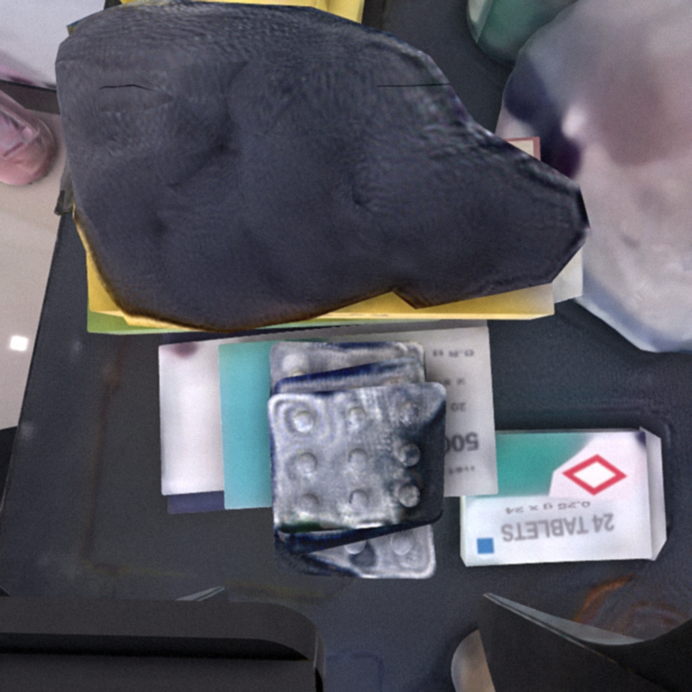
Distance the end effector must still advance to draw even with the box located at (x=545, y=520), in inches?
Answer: 4.5
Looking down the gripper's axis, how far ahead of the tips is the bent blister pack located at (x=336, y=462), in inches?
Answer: 1.9
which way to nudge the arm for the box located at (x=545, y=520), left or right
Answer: right
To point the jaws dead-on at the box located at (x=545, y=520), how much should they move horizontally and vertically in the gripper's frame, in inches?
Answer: 4.2 to the right / 2.7 down
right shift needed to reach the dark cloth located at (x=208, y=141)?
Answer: no
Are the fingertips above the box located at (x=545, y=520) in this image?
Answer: no
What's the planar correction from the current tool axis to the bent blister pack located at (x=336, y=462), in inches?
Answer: 0.3 to the left / 0.6 up
